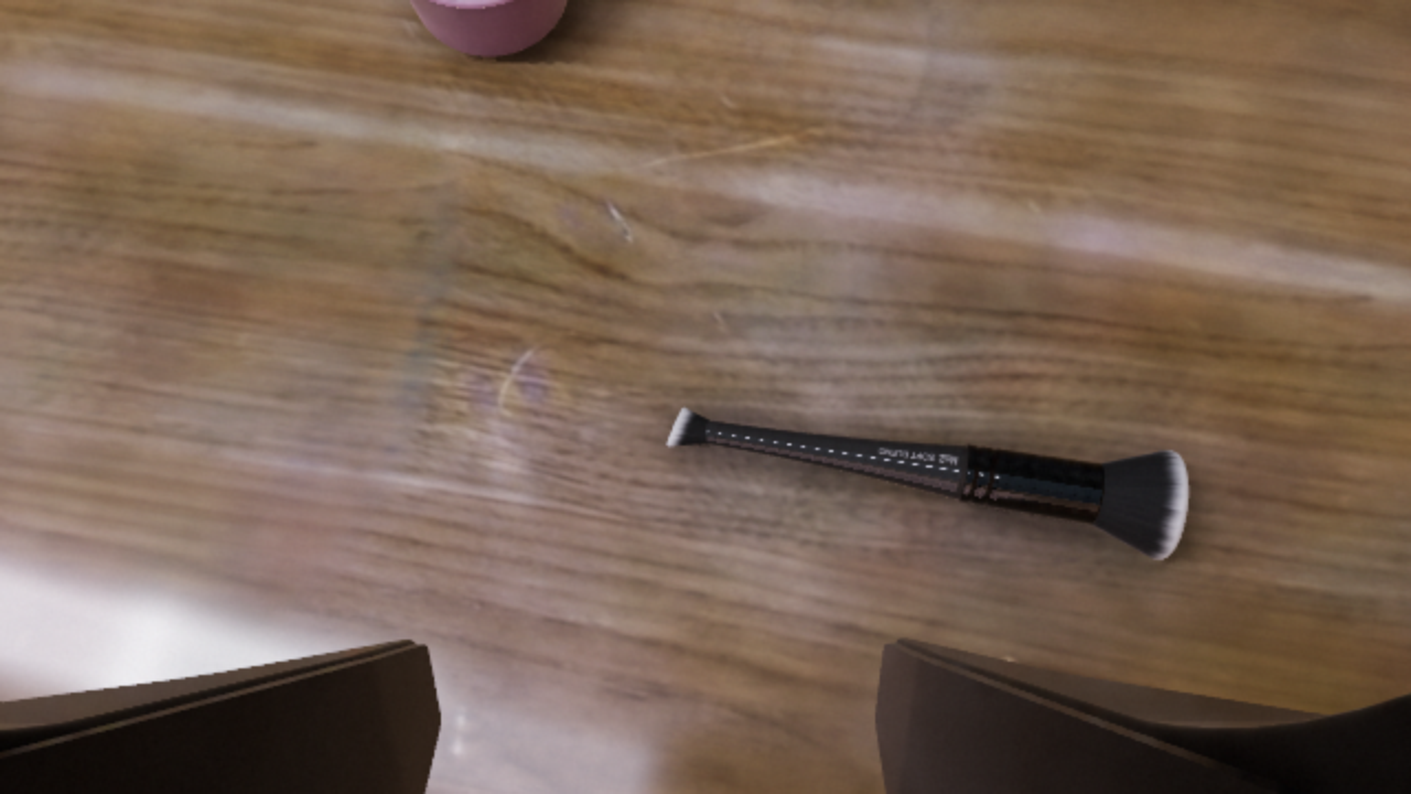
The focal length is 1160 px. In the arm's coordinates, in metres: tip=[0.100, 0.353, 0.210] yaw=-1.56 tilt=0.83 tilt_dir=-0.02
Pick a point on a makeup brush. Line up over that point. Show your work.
Makeup brush: pixel (1070, 486)
Where the gripper would land: (664, 679)
Error right in the image ≈ 0.114 m
Error up in the image ≈ 0.053 m
Image right, in the arm's axes = (cos(yaw), sin(yaw)) = (cos(-1.56), sin(-1.56)) = (0.011, -1.000)
Image up, in the arm's axes = (-sin(yaw), cos(yaw)) = (1.000, 0.011)
Move = error right × image right + error up × image up = 0.114 × (0.011, -1.000) + 0.053 × (1.000, 0.011) = (0.054, -0.113) m
Goal = tip + move = (0.100, 0.353) + (0.054, -0.113) = (0.154, 0.240) m
Distance to move = √(0.054² + (-0.113)²) = 0.125 m
Lined up before moving (within 0.02 m)? 0.125 ≥ 0.02, so no
